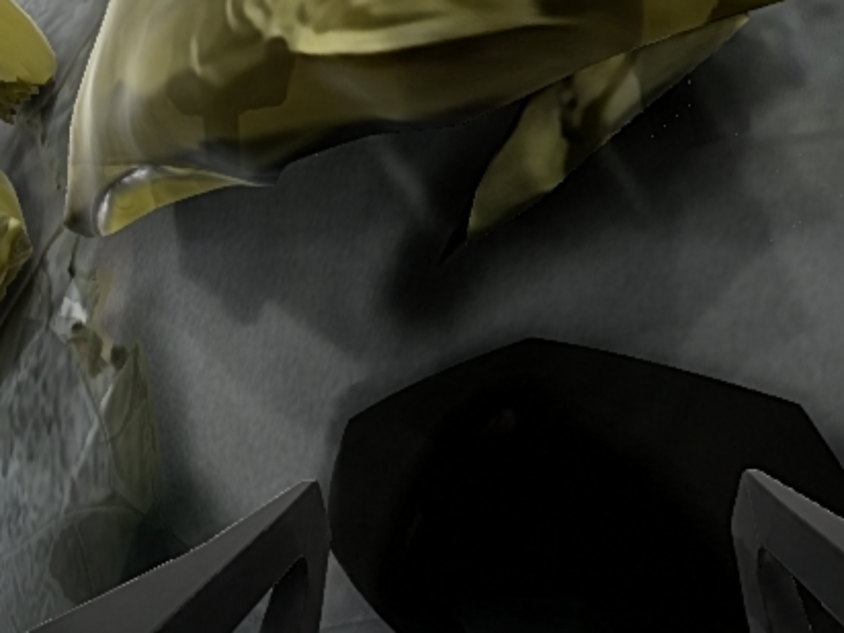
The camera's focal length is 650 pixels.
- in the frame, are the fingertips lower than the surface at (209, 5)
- Yes.
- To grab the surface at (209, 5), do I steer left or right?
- From the hand's current position, the surface at (209, 5) is to the left.
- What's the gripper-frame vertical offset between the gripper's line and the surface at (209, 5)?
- To bring the jaws onto the surface at (209, 5) vertically in the wrist view, the gripper should travel 100 mm up.
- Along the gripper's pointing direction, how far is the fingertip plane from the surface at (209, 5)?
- Moving straight along its axis, the tool tip reaches the level of the surface at (209, 5) after 154 mm.
